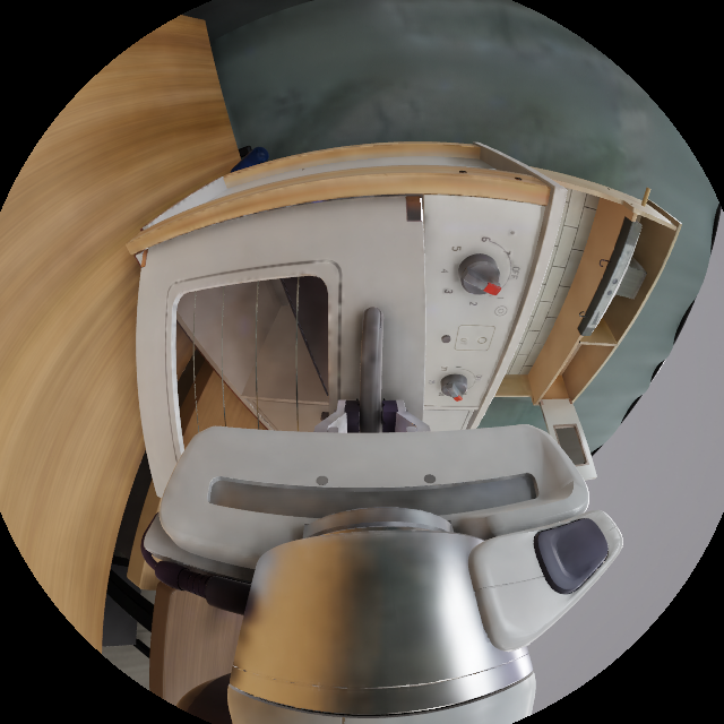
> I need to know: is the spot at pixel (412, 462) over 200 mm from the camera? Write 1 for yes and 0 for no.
0
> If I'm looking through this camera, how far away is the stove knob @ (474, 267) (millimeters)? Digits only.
211
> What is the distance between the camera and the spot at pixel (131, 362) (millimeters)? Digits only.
263
